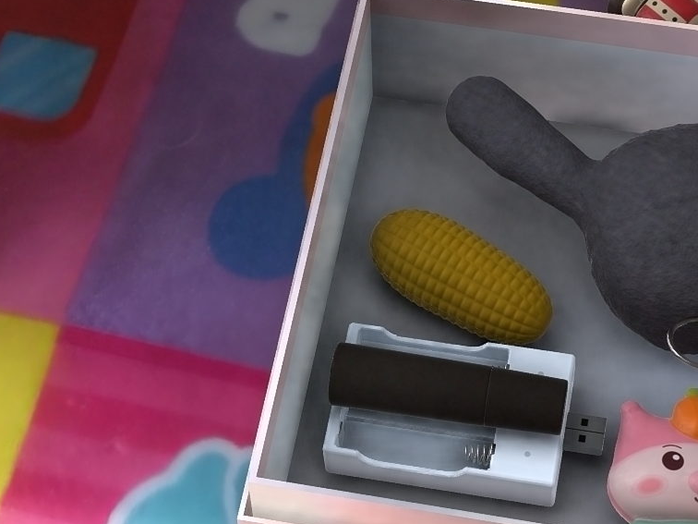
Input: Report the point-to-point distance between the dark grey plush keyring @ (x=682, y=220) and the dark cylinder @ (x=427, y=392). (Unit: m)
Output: 0.097
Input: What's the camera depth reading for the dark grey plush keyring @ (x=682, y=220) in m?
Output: 0.727
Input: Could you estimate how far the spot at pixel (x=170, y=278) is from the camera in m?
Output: 0.803
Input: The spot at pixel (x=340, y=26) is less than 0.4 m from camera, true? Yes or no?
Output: No.
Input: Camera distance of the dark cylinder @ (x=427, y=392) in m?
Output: 0.731
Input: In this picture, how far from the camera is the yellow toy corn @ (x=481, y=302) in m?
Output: 0.763
